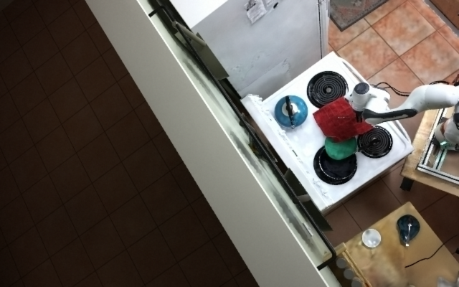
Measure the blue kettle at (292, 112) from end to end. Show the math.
Actual size ≈ 19.7 cm
Edge pixels: (273, 112), (307, 112)
Size in pixels = 307 - 273 = 34 px
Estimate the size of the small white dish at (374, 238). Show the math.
Actual size ≈ 9.8 cm
Edge pixels: (365, 244), (377, 231)
Size in pixels = √((377 - 365)² + (244 - 231)²) = 18 px
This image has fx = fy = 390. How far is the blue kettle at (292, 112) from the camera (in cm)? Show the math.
Distance = focal length × actual size / size in pixels = 390 × 19.7 / 34 = 226.0 cm
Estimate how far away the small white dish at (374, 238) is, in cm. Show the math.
Distance = focal length × actual size / size in pixels = 390 × 9.8 / 18 = 212.3 cm
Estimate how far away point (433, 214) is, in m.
2.889
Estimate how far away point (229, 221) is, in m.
1.076
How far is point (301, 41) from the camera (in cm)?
254.4
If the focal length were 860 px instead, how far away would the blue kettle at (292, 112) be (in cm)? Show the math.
Distance = focal length × actual size / size in pixels = 860 × 19.7 / 34 = 498.3 cm
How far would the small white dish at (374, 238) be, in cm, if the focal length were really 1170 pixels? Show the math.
Distance = focal length × actual size / size in pixels = 1170 × 9.8 / 18 = 637.0 cm
